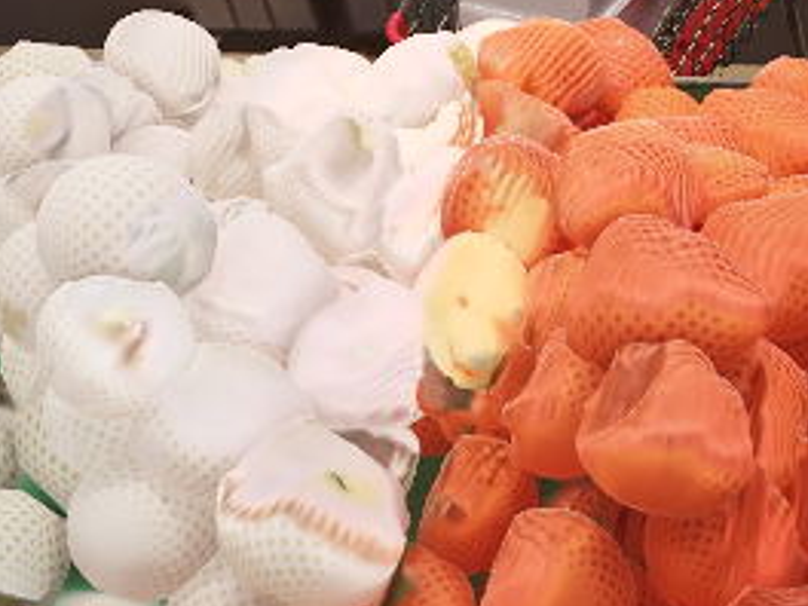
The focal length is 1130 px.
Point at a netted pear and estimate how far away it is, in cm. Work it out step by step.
Pixel: (108, 203)
Opposite edges: (37, 215), (216, 233)
Size in pixels = √((216 − 37)² + (233 − 215)²) = 180 px
Real size ≈ 9.8 cm
Distance from the camera = focal length × real size ÷ size in pixels = 1130 × 9.8 ÷ 180 = 61.5 cm
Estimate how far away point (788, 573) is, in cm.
59.6
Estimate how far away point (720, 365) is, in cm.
60.9
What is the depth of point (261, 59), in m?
1.07
